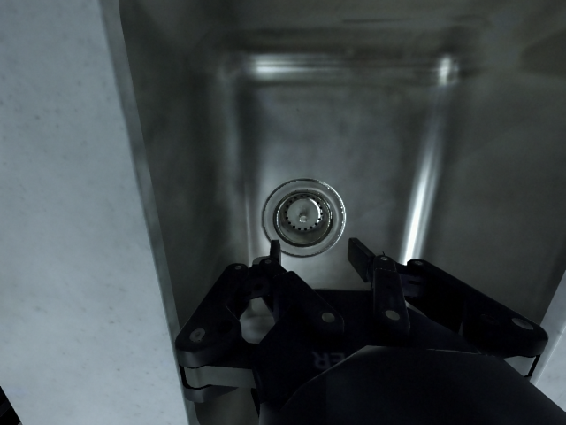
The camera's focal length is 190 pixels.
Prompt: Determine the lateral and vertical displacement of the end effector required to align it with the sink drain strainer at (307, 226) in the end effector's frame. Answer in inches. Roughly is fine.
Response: It's 1 inch right and 1 inch down.

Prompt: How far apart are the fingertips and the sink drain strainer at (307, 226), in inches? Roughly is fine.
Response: 5 inches away.

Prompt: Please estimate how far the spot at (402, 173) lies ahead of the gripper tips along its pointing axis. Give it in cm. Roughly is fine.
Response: Around 9 centimetres forward.

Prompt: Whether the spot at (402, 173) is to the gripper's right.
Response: Yep

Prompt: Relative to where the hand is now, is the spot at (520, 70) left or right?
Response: Right for the spot at (520, 70).

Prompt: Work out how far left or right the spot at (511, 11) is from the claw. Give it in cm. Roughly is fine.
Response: Approximately 15 centimetres right.

